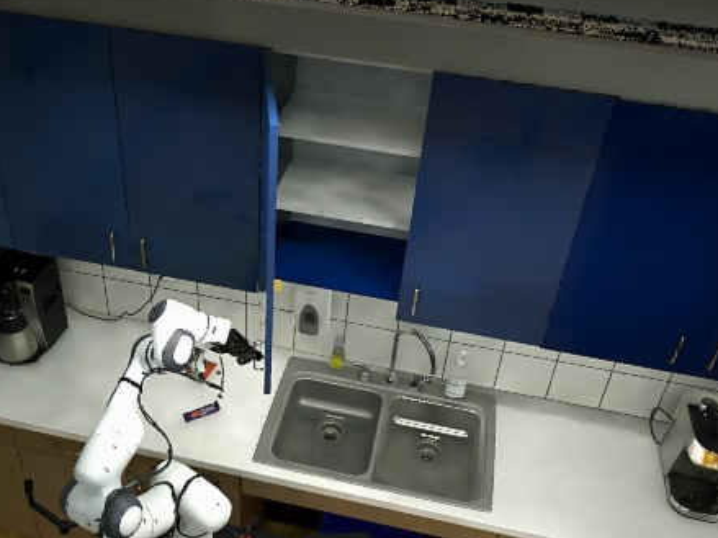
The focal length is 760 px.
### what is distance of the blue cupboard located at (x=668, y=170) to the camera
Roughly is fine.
Close to 2.0 m.

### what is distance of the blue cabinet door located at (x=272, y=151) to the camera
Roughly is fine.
Close to 1.7 m.

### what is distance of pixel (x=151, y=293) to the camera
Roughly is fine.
Close to 3.1 m.

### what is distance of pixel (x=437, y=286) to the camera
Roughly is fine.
Close to 2.4 m.

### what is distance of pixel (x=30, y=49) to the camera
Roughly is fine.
Close to 2.1 m.

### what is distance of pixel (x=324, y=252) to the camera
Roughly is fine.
Close to 2.6 m.

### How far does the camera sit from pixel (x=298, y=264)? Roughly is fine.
The depth is 2.5 m.

